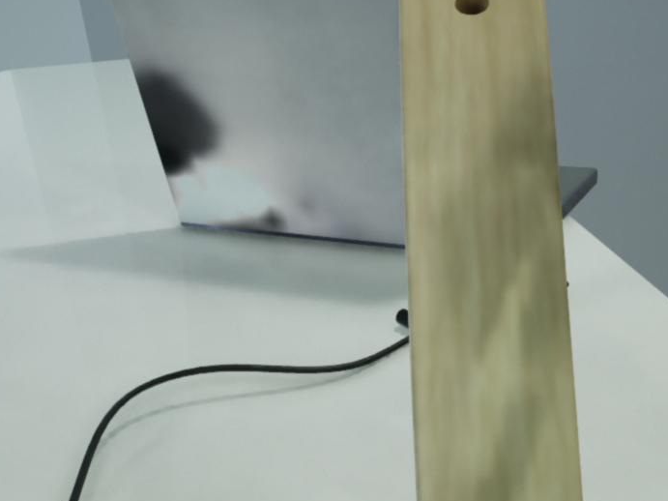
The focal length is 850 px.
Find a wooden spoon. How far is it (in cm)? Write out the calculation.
Location: (484, 370)
Edges: (411, 399), (575, 393)
Size in pixels = sqrt((575 - 411)^2 + (399 - 393)^2) = 164 px
Physical size ≈ 2.2 cm
Distance from the camera = focal length * physical size / size in pixels = 850 * 2.2 / 164 = 11.4 cm
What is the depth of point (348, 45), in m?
0.551
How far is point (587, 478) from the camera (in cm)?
36.0
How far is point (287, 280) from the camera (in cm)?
58.9
